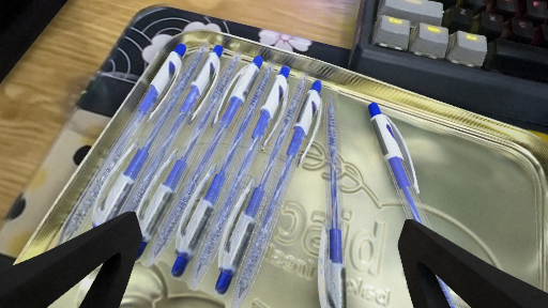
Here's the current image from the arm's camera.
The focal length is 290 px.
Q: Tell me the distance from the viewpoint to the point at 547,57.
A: 0.176 meters
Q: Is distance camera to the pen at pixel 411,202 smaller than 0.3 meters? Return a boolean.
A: true
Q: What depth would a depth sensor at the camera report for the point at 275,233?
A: 0.157 meters
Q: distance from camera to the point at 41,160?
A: 0.174 meters
